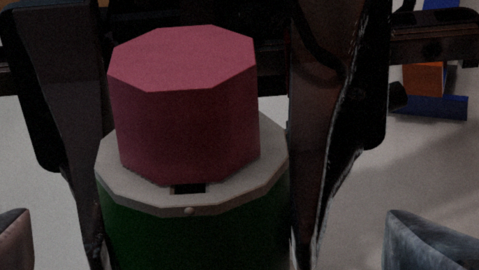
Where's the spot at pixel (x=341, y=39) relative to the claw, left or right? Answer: right
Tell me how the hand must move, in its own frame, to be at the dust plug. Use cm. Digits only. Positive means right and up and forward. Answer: 0, 0, 4
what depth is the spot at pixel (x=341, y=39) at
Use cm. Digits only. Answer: 20
